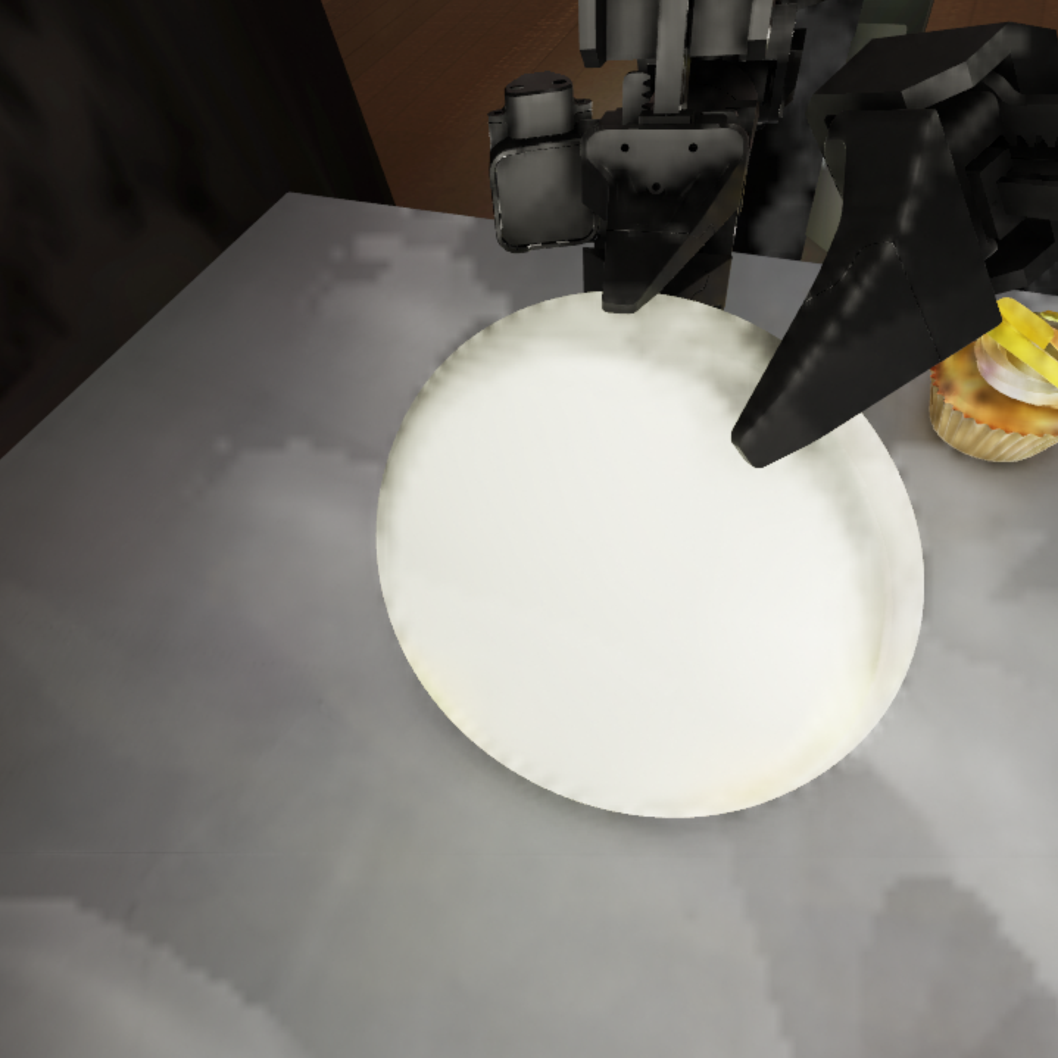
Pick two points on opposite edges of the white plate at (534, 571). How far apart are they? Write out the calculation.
Physical size ≈ 17.9 cm
Opposite edges: (437, 368), (853, 747)
Apparent size = √((853 − 437)² + (747 − 368)²) = 563 px
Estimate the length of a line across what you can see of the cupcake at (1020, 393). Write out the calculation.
Physical size ≈ 7.4 cm
Opposite edges: (1013, 298), (1026, 457)
Apparent size = √((1026 − 1013)² + (457 − 298)²) = 160 px
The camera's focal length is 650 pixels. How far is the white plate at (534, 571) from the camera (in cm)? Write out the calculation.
Distance from the camera = focal length × physical size ÷ apparent size = 650 × 17.9 ÷ 563 = 20.7 cm
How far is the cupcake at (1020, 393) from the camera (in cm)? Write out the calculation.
Distance from the camera = focal length × physical size ÷ apparent size = 650 × 7.4 ÷ 160 = 30.1 cm
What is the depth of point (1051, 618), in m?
0.268
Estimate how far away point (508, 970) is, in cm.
23.0
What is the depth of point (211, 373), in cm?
46.9
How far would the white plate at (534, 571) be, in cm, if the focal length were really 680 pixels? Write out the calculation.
Distance from the camera = focal length × physical size ÷ apparent size = 680 × 17.9 ÷ 563 = 21.6 cm
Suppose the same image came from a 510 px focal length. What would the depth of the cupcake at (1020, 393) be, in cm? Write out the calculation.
Distance from the camera = focal length × physical size ÷ apparent size = 510 × 7.4 ÷ 160 = 23.6 cm
